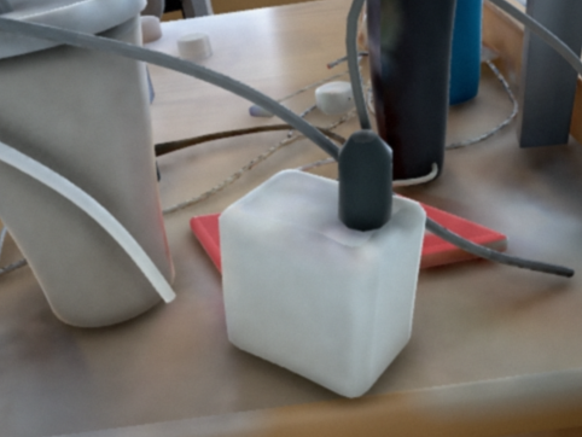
Which is at less depth: the dark grey cord located at <164, 60> or pixel <535, 328>? -> the dark grey cord located at <164, 60>
Is it more than 260 mm from the camera to the white charger located at <313, 281>? -> no
Say the depth of pixel <166, 313>. Measure in millimetres. -> 248 mm
